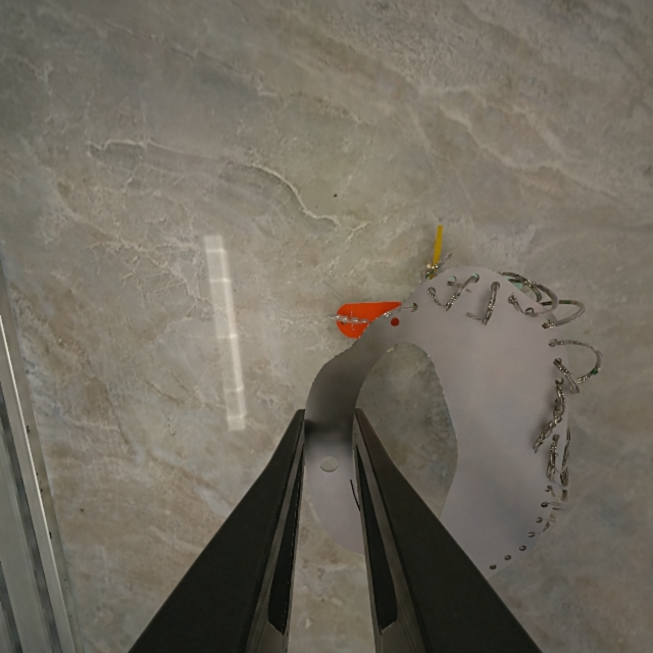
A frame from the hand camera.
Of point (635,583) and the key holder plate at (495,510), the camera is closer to the key holder plate at (495,510).
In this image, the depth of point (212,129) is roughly 13cm.
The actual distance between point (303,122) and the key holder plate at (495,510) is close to 25cm.
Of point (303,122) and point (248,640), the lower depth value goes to point (248,640).
